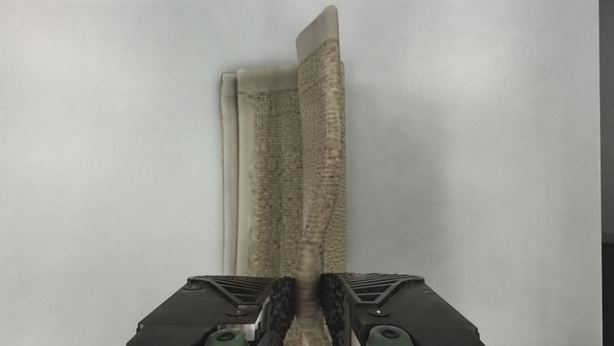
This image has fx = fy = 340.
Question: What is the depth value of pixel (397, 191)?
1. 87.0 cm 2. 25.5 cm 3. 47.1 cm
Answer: 2

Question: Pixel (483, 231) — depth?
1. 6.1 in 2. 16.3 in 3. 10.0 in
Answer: 3

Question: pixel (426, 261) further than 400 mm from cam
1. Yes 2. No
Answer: 2

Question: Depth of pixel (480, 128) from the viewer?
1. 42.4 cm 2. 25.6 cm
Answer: 2

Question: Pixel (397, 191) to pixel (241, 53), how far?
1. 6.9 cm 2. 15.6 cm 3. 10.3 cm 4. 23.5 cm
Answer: 2

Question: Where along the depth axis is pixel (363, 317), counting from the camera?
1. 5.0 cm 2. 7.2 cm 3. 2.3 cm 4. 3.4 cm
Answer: 2

